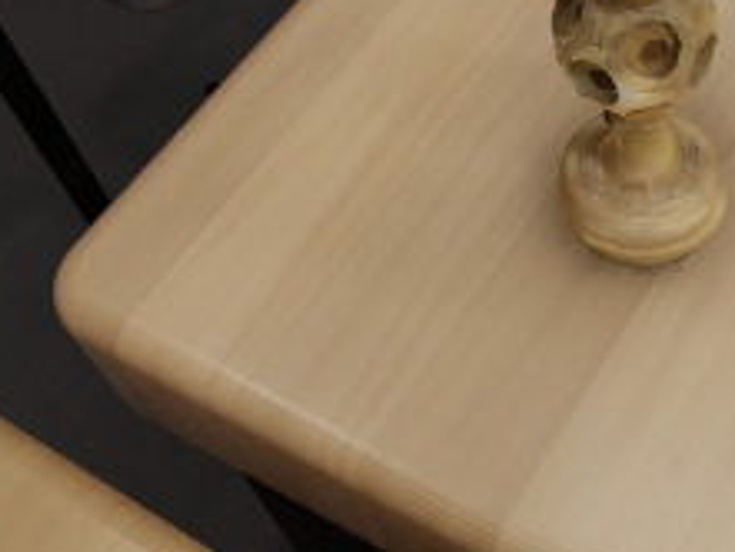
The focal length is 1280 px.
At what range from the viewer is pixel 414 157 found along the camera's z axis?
0.242m

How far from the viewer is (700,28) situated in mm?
179

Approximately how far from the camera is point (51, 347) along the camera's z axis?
1.452m

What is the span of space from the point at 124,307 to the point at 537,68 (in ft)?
0.290

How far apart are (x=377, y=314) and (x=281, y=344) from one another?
0.017 metres

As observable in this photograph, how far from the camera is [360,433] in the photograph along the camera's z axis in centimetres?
21.4

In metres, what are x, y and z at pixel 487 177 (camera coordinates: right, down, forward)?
(0.022, -0.018, 0.236)

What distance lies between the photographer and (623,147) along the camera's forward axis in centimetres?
20.9

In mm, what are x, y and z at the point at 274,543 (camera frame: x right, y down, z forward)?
(-84, 256, 1280)

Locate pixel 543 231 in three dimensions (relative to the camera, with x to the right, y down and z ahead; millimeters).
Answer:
(32, -8, 228)

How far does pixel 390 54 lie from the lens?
10.11 inches

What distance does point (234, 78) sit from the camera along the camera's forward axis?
0.261 metres

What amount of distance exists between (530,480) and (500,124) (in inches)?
2.85

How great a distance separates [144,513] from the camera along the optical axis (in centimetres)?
21.6

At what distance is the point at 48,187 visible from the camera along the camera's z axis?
1572 mm
